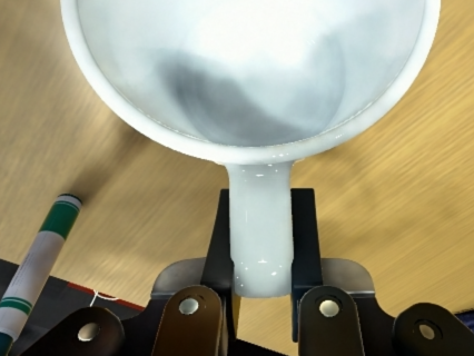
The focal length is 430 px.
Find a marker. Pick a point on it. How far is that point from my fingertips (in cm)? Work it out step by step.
Where the fingertips would meet: pixel (268, 213), depth ≈ 13.3 cm
Marker: pixel (49, 234), depth ≈ 27.1 cm
Ahead = object depth − fingertip depth = 27.1 − 13.3 = 13.8 cm
Right of the fingertips ≈ -14.4 cm
Down from the fingertips ≈ 4.2 cm
Total distance = √(ahead² + right² + down²) = √(13.8² + (-14.4)² + 4.2²) = 20.4 cm
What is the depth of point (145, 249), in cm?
34.0
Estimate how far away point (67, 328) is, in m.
0.083
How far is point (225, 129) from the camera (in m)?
0.181
